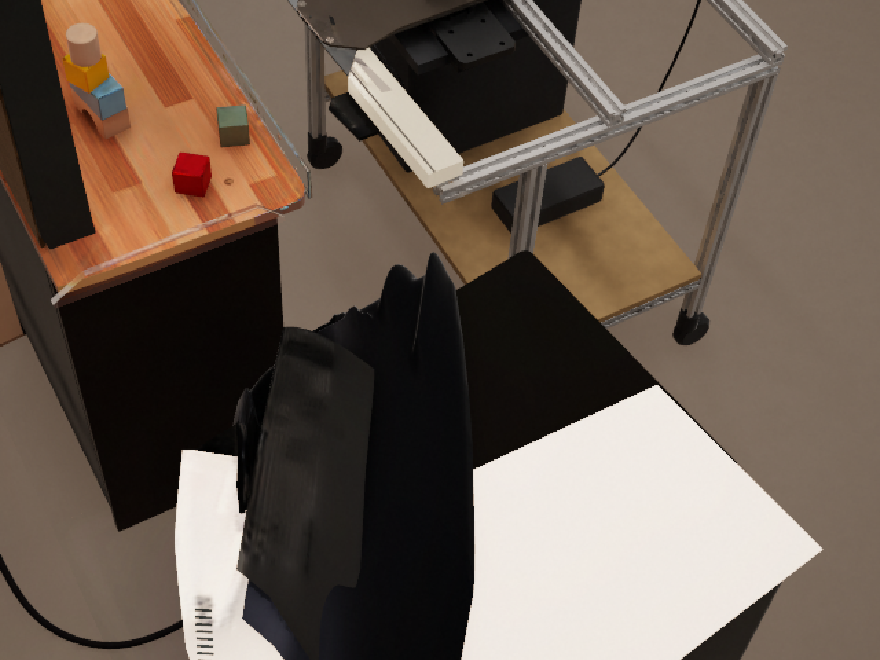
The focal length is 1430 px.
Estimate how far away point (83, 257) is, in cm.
132.9
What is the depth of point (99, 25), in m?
1.518
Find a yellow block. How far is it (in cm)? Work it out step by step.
Location: (73, 76)
Endpoints: (64, 73), (108, 73)
Span in the image = 108 - 64 = 44 px
True span ≈ 4.1 cm
Distance from the camera = focal length · true span / span in the image = 1430 · 4.1 / 44 = 133.2 cm
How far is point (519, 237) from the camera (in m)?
1.555
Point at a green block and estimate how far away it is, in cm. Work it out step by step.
Location: (234, 136)
Endpoints: (231, 106), (235, 145)
Span in the image = √((235 - 231)² + (145 - 106)²) = 39 px
True span ≈ 3.9 cm
Distance from the camera = focal length · true span / span in the image = 1430 · 3.9 / 39 = 143.0 cm
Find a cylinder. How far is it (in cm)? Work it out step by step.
Location: (81, 35)
Endpoints: (79, 23), (88, 67)
Span in the image = √((88 - 79)² + (67 - 23)²) = 45 px
True span ≈ 4.1 cm
Distance from the camera = focal length · true span / span in the image = 1430 · 4.1 / 45 = 130.3 cm
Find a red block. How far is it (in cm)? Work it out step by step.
Location: (190, 173)
Endpoints: (188, 195), (194, 154)
Span in the image = √((194 - 188)² + (195 - 154)²) = 41 px
True span ≈ 4.0 cm
Distance from the camera = focal length · true span / span in the image = 1430 · 4.0 / 41 = 139.5 cm
